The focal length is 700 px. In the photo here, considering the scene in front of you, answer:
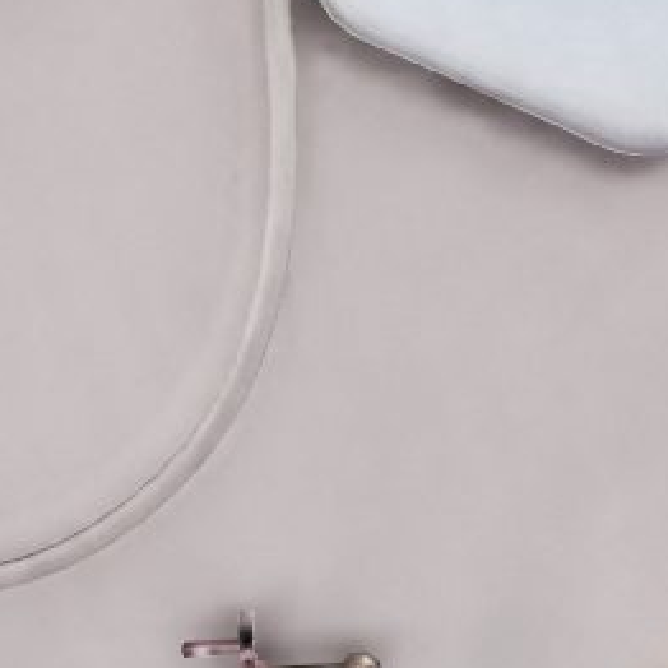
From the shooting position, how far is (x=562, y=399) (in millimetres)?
142

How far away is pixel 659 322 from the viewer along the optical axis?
140mm

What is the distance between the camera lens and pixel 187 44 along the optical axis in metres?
0.119

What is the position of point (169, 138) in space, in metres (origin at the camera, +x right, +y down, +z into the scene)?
(-0.030, -0.036, 0.123)

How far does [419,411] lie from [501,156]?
0.051 metres

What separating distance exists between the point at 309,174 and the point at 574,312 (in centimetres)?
5.7

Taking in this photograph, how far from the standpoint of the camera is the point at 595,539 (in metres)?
0.150

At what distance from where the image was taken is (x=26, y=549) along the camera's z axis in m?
0.141

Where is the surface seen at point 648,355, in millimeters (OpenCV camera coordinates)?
(60, 3, 141)

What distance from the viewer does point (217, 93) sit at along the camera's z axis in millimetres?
122

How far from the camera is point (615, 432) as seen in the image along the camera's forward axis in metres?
0.145

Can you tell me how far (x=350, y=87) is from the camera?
124mm

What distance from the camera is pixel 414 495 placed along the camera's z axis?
145mm

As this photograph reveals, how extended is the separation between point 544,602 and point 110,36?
0.140 m

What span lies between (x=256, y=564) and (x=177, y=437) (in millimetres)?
32

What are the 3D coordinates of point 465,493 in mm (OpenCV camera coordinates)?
(25, 31, 146)
